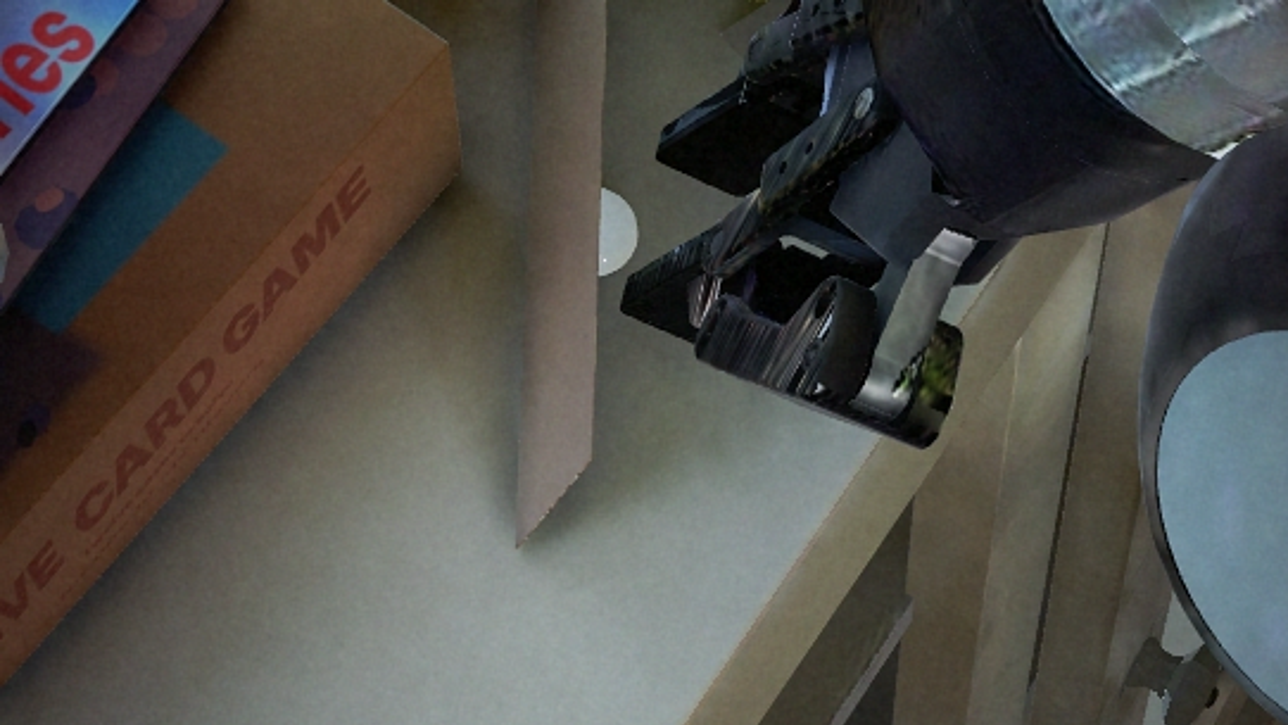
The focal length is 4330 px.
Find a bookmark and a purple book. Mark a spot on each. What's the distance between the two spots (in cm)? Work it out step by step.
Bookmark: at (573, 62), depth ≈ 88.8 cm
Purple book: at (48, 169), depth ≈ 84.3 cm
Offset across the image ≈ 10.3 cm
Depth offset = 88.8 − 84.3 = 4.5 cm
Distance = √(offset across the image² + depth offset²) = √(10.3² + 4.5²) = 11.2 cm
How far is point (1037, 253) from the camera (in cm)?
92.8
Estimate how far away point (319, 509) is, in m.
0.877
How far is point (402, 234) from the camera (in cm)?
89.9
